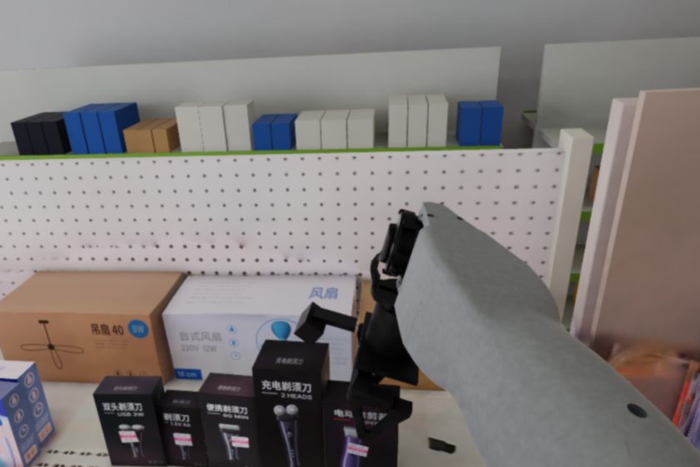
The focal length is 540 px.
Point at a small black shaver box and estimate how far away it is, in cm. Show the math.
Location: (190, 431)
Endpoints: (175, 390), (187, 466)
Size in the image = sqrt((187 - 175)**2 + (466 - 390)**2) = 77 px
True size ~ 10.5 cm
Distance = focal length * true size / size in the image = 540 * 10.5 / 77 = 73.6 cm
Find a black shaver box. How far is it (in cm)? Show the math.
Location: (125, 427)
Endpoints: (128, 375), (131, 465)
Size in the image = sqrt((131 - 128)**2 + (465 - 375)**2) = 90 px
True size ~ 12.6 cm
Distance = focal length * true size / size in the image = 540 * 12.6 / 90 = 75.6 cm
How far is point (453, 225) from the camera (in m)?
0.485
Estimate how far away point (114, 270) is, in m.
0.976
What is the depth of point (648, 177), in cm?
64.5
